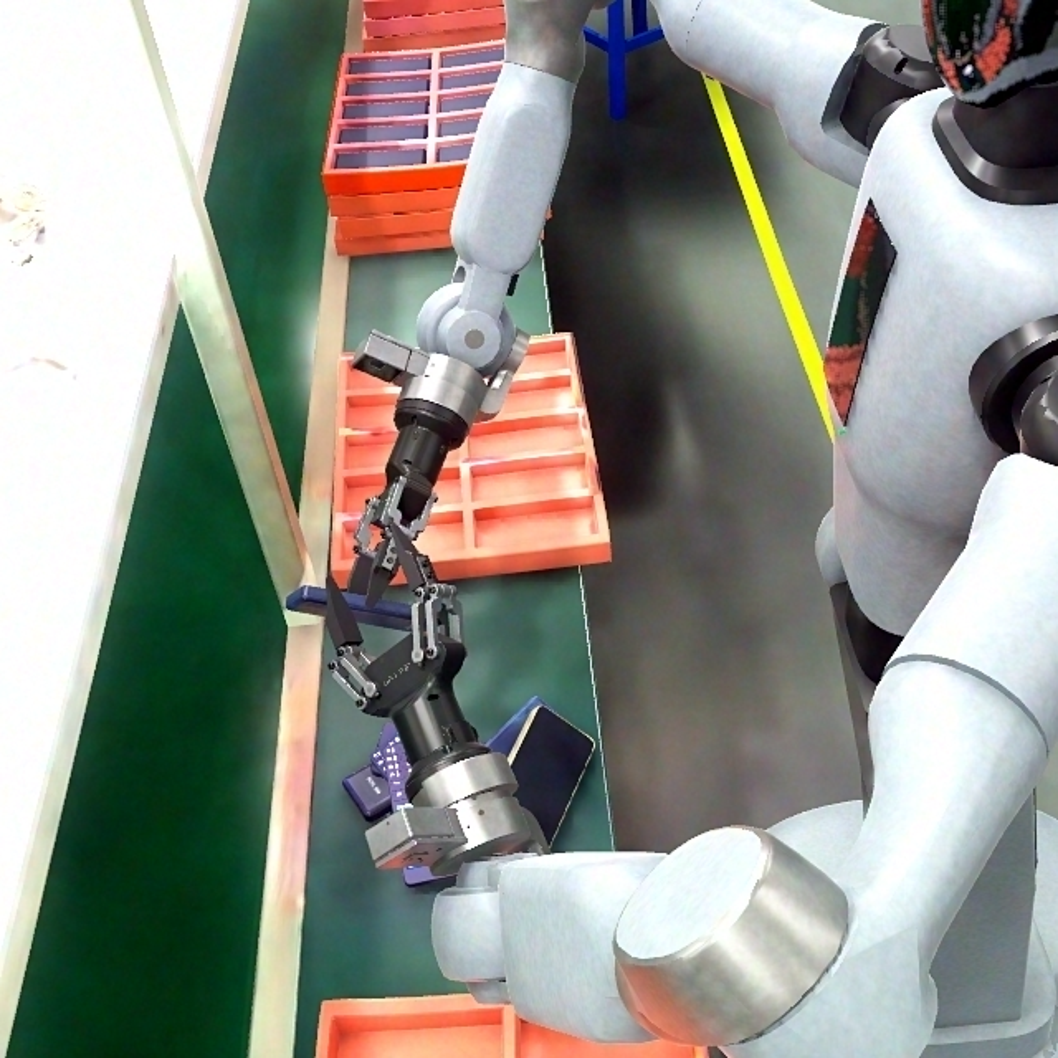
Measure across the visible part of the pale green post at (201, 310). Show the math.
True span ≈ 4.4 cm
Opposite edges: (185, 316), (232, 301)
Span in the image = √((232 − 185)² + (316 − 301)²) = 49 px
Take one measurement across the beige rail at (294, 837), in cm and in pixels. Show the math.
True span ≈ 4.0 cm
Opposite edges: (267, 835), (309, 839)
Span in the image = √((309 − 267)² + (839 − 835)²) = 42 px
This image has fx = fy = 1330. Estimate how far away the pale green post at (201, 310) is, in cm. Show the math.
Depth = focal length × true span ÷ span in the image = 1330 × 4.4 ÷ 49 = 119.4 cm
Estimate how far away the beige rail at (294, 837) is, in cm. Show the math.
Depth = focal length × true span ÷ span in the image = 1330 × 4.0 ÷ 42 = 126.7 cm
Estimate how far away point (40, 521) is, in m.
0.89
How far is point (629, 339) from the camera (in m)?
3.01
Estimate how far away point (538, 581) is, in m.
1.47
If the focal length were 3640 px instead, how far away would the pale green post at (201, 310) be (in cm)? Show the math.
Depth = focal length × true span ÷ span in the image = 3640 × 4.4 ÷ 49 = 326.9 cm
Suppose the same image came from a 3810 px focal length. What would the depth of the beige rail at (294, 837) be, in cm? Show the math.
Depth = focal length × true span ÷ span in the image = 3810 × 4.0 ÷ 42 = 362.9 cm
